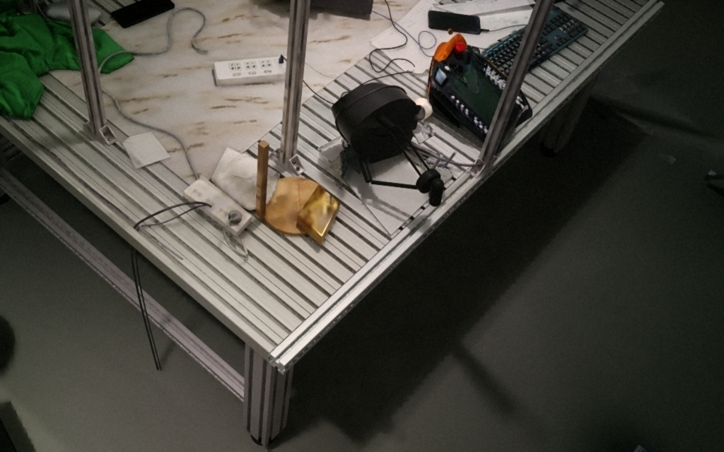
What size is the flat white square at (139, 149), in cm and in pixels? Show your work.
Physical size ≈ 8.3 cm
Endpoints: (128, 154), (160, 143)
Apparent size = √((160 − 128)² + (154 − 143)²) = 34 px
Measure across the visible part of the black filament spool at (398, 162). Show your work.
Physical size ≈ 34.5 cm
Endpoints: (343, 96), (436, 206)
Apparent size = √((436 − 343)² + (206 − 96)²) = 144 px
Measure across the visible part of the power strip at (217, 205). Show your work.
Physical size ≈ 6.8 cm
Endpoints: (209, 216), (226, 195)
Apparent size = √((226 − 209)² + (216 − 195)²) = 27 px
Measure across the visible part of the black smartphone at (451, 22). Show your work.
Physical size ≈ 16.2 cm
Endpoints: (427, 19), (480, 26)
Apparent size = √((480 − 427)² + (26 − 19)²) = 53 px
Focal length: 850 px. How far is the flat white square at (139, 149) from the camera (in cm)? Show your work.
Distance = focal length × physical size ÷ apparent size = 850 × 8.3 ÷ 34 = 207.5 cm
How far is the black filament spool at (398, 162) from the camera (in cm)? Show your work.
Distance = focal length × physical size ÷ apparent size = 850 × 34.5 ÷ 144 = 203.6 cm
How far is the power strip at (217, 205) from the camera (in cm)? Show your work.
Distance = focal length × physical size ÷ apparent size = 850 × 6.8 ÷ 27 = 214.1 cm
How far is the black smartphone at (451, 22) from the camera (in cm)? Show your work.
Distance = focal length × physical size ÷ apparent size = 850 × 16.2 ÷ 53 = 259.8 cm
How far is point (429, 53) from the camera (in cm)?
248.1
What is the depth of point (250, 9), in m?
2.50
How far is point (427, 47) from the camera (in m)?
2.50
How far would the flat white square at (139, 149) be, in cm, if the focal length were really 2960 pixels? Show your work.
Distance = focal length × physical size ÷ apparent size = 2960 × 8.3 ÷ 34 = 722.6 cm
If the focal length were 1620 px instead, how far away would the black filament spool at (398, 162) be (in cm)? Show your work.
Distance = focal length × physical size ÷ apparent size = 1620 × 34.5 ÷ 144 = 388.1 cm
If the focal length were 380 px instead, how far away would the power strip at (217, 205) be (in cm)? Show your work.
Distance = focal length × physical size ÷ apparent size = 380 × 6.8 ÷ 27 = 95.7 cm
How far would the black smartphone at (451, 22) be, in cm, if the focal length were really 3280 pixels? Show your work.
Distance = focal length × physical size ÷ apparent size = 3280 × 16.2 ÷ 53 = 1002.6 cm
